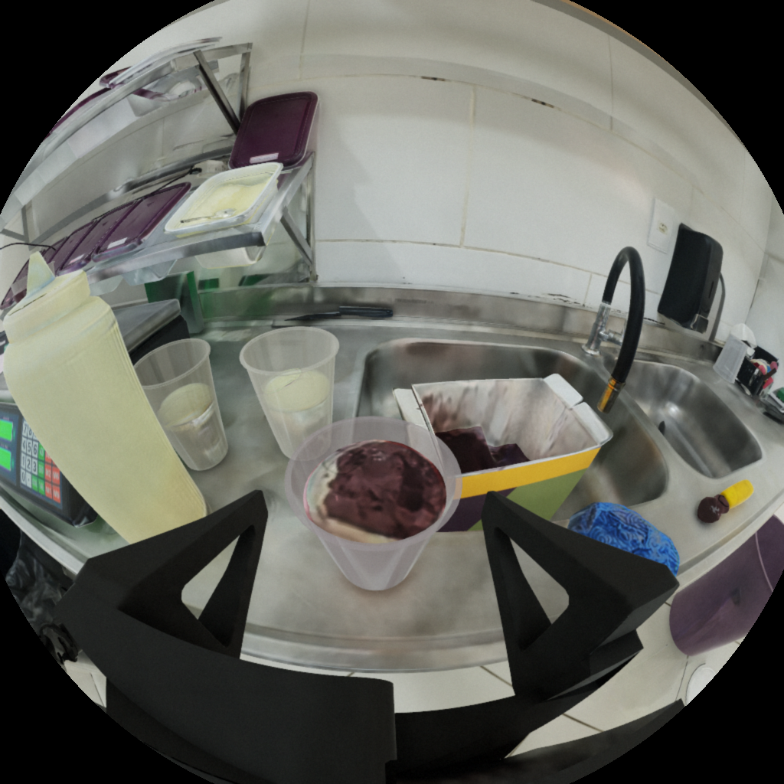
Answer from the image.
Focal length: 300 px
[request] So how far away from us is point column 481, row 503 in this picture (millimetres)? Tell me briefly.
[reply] Roughly 266 mm from the viewpoint.
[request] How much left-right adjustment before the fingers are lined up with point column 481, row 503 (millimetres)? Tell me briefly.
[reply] Around 99 mm right.
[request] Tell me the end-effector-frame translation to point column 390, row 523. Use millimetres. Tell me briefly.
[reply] About 7 mm right, 18 mm down and 8 mm forward.
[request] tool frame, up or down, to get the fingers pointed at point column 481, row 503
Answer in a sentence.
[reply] In the gripper frame, the vertical direction toward point column 481, row 503 is down.
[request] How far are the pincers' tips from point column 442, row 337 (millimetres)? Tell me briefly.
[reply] 425 mm in a straight line.
